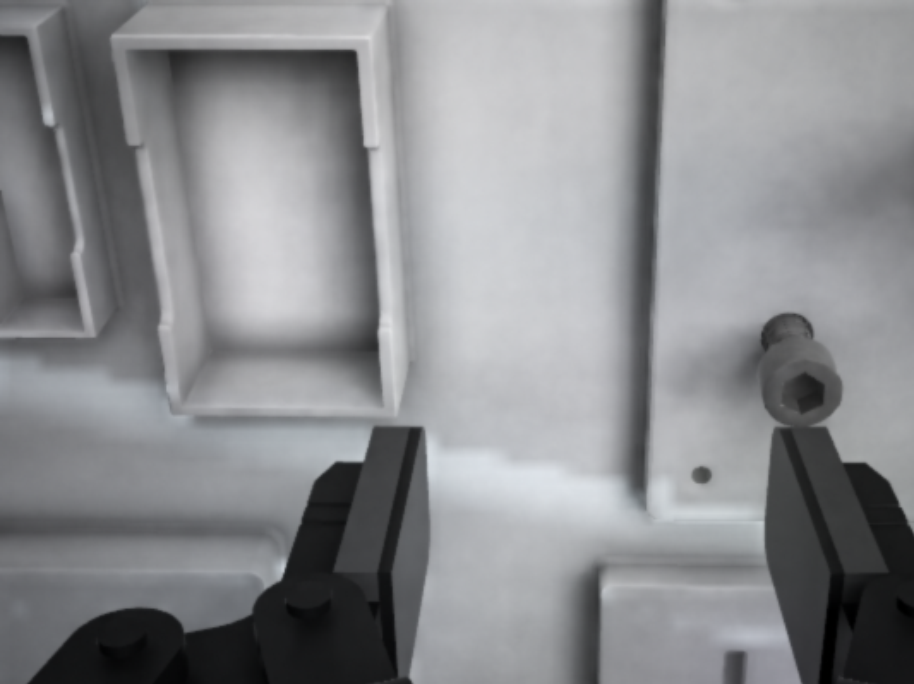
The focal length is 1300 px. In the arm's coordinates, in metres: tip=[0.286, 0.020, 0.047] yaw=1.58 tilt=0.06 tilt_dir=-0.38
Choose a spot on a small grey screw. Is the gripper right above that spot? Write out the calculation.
Small grey screw: pixel (789, 374)
Where the gripper would land: (594, 304)
Offset right in the image ≈ 0.031 m
Offset up in the image ≈ 0.002 m
Image right, in the arm's axes = (cos(yaw), sin(yaw)) = (cos(1.58), sin(1.58)) = (-0.009, 1.000)
Image up, in the arm's axes = (-sin(yaw), cos(yaw)) = (-1.000, -0.009)
Move = offset right × image right + offset up × image up = 0.031 × (-0.009, 1.000) + 0.002 × (-1.000, -0.009) = (-0.002, 0.031) m
New position = tip + move = (0.286, 0.020) + (-0.002, 0.031) = (0.284, 0.051) m
Length of the move = √((-0.002)² + 0.031²) = 0.031 m
Lined up (within 0.02 m)? 0.031 ≥ 0.02, so no
